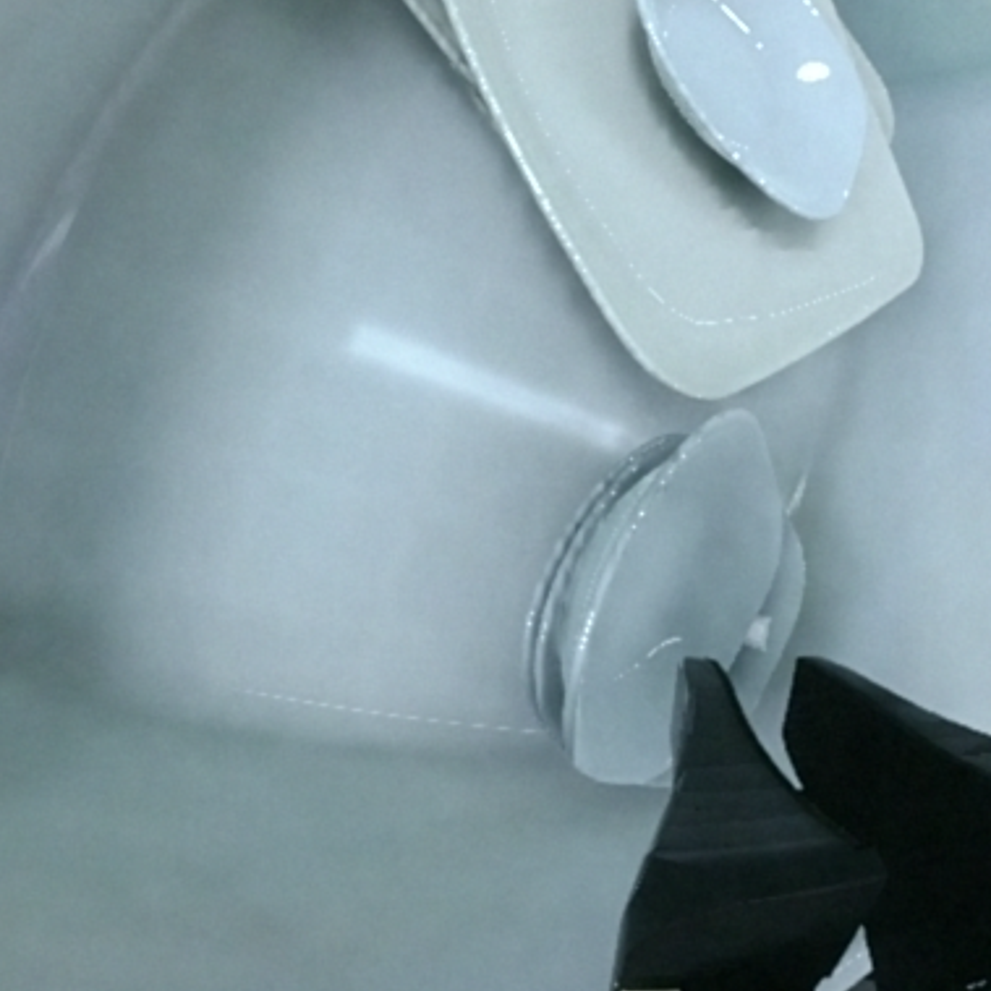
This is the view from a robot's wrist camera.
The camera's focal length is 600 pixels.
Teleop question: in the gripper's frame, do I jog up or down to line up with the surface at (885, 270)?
up
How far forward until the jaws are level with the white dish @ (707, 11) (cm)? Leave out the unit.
13.3
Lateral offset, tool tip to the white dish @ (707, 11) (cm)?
right 2.3
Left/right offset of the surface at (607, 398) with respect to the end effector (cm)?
left 1.8
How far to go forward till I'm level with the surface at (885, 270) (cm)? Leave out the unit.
17.1
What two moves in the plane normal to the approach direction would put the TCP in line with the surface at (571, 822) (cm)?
left 3.4; down 7.9
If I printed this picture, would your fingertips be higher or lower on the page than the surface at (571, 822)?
higher
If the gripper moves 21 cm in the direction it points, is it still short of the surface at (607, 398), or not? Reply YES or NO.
NO
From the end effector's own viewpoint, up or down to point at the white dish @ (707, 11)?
up
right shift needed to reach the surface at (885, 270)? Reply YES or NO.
YES
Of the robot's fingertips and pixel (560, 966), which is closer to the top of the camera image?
the robot's fingertips
